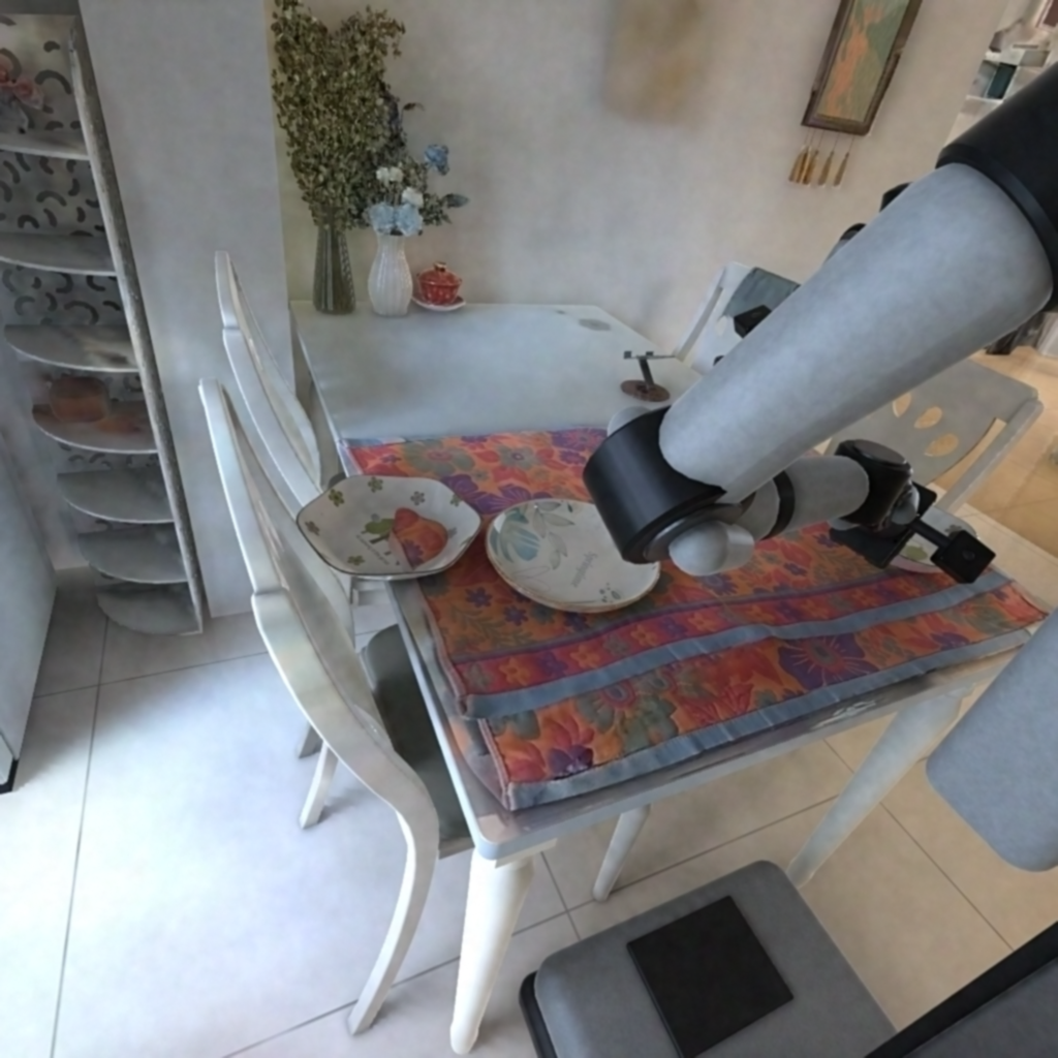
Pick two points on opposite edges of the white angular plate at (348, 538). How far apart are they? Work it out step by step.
True span ~ 19.9 cm
Edges: (296, 523), (478, 532)
Span in pixels = sqrt((478 - 296)**2 + (532 - 523)**2) = 182 px
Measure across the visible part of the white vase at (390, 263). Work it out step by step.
True span ~ 16.6 cm
Edges: (390, 234), (390, 315)
Span in pixels = 315 - 234 = 81 px
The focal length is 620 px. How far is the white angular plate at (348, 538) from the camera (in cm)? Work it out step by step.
Distance from the camera = focal length * true span / span in pixels = 620 * 19.9 / 182 = 67.8 cm
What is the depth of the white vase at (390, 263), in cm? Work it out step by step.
Distance from the camera = focal length * true span / span in pixels = 620 * 16.6 / 81 = 127.1 cm
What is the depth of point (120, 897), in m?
1.052
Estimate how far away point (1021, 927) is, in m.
1.227
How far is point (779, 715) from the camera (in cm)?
59.7
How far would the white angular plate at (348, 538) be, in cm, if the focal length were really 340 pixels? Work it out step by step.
Distance from the camera = focal length * true span / span in pixels = 340 * 19.9 / 182 = 37.2 cm
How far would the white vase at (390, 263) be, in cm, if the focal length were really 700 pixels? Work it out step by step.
Distance from the camera = focal length * true span / span in pixels = 700 * 16.6 / 81 = 143.5 cm
